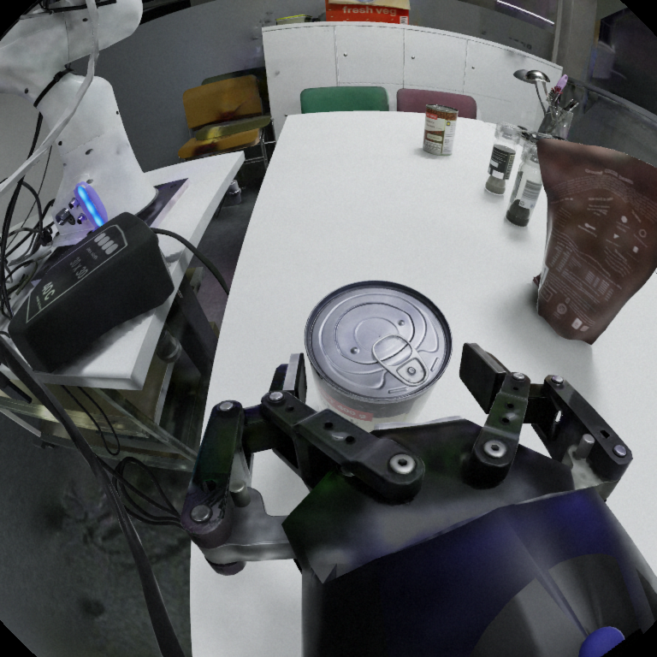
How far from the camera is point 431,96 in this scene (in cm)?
120.2

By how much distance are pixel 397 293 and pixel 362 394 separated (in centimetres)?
6.5

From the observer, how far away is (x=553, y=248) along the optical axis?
0.826 ft

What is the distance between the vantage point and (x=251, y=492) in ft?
0.251

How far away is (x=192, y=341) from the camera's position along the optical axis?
632 mm

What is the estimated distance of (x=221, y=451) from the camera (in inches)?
3.24

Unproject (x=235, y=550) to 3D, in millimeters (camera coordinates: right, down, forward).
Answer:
(-24, 57, 60)

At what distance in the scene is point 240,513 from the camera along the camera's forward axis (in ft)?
0.226

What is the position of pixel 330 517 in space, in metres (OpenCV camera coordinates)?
(0.001, 0.045, 0.062)

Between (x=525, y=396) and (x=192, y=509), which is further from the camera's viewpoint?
(x=525, y=396)

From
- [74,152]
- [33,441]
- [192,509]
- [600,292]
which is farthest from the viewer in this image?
[33,441]

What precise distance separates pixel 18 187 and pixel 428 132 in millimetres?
766

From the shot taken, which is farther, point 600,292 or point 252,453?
point 600,292

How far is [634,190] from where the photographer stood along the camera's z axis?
0.472 ft

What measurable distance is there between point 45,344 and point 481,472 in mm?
363

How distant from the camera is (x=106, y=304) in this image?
0.800 ft

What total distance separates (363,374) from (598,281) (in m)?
0.264
